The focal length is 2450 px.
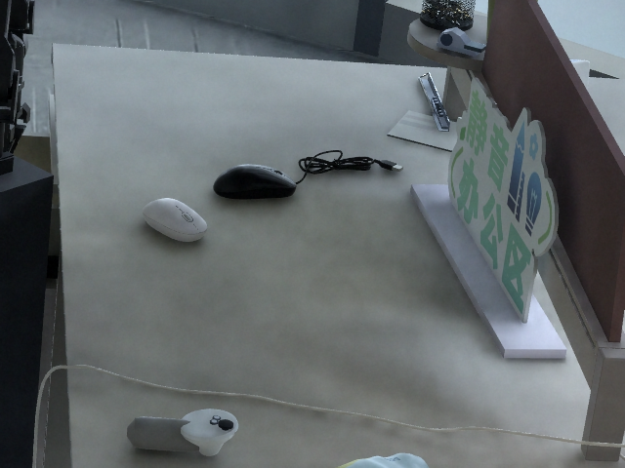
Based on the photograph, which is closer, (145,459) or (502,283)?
(145,459)

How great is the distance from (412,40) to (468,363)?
2.374 feet

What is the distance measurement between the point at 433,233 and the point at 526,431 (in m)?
0.527

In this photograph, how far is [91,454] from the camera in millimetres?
2666

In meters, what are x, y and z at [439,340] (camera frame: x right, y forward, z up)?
(0.157, 3.006, -0.131)

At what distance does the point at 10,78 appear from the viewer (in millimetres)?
3260

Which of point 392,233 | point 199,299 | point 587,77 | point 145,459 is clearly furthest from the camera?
point 587,77

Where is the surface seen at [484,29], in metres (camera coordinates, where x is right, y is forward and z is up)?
(0.253, 3.597, 0.301)

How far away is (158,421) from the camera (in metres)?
2.677

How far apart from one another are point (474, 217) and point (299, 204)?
245 millimetres

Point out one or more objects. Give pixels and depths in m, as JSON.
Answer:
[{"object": "black mouse", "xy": [279, 181], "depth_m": 3.329}, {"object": "narrow metal bar", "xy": [444, 124], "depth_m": 3.622}, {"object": "hand controller", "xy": [184, 433], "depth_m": 2.666}, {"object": "white card", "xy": [424, 128], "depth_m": 3.617}, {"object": "white mouse", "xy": [181, 214], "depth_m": 3.186}]

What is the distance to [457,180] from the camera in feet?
10.930

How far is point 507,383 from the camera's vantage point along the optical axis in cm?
292.4

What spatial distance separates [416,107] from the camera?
3.696 metres

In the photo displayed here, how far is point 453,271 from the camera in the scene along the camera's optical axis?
3.190m

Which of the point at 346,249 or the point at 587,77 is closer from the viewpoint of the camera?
the point at 346,249

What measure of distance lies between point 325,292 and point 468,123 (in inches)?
13.85

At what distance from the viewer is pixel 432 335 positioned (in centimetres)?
301.6
